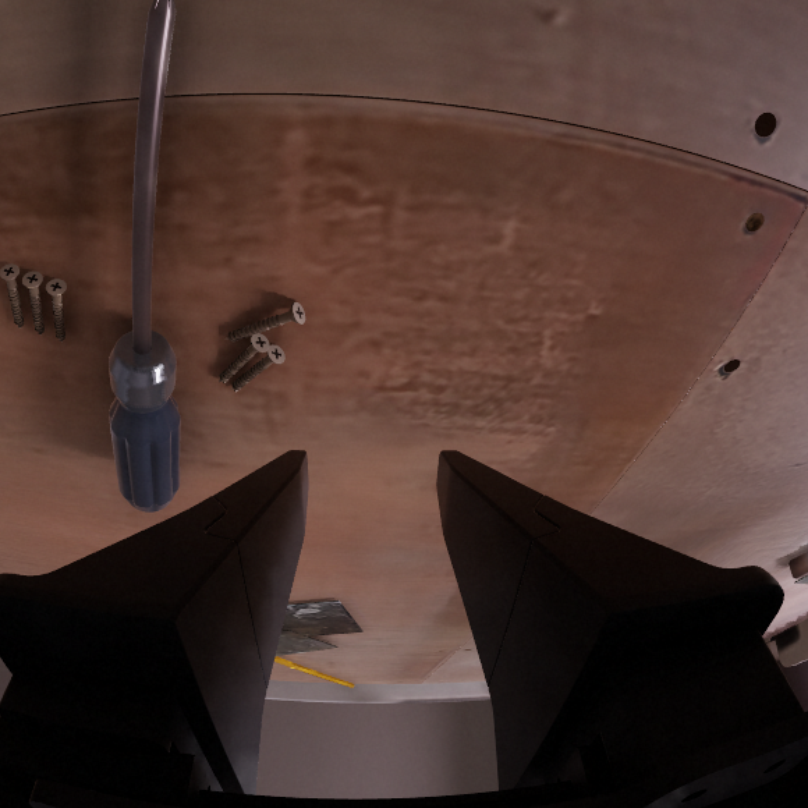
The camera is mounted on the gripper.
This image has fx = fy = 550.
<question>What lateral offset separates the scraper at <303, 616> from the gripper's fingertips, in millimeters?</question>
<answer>47 to the left</answer>
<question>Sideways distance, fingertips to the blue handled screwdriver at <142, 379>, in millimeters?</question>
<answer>70 to the left</answer>
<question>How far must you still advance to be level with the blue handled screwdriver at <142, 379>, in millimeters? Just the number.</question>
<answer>41</answer>
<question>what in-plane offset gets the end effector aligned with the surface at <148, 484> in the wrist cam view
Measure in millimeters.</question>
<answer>86 to the left, 54 down</answer>
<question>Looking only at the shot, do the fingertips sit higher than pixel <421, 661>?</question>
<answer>yes</answer>
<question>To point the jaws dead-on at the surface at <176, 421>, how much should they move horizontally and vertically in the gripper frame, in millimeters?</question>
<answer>69 to the left, 25 down</answer>
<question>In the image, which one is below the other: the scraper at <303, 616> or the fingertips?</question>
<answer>the scraper at <303, 616></answer>
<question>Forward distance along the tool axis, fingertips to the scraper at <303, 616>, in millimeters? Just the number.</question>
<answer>185</answer>
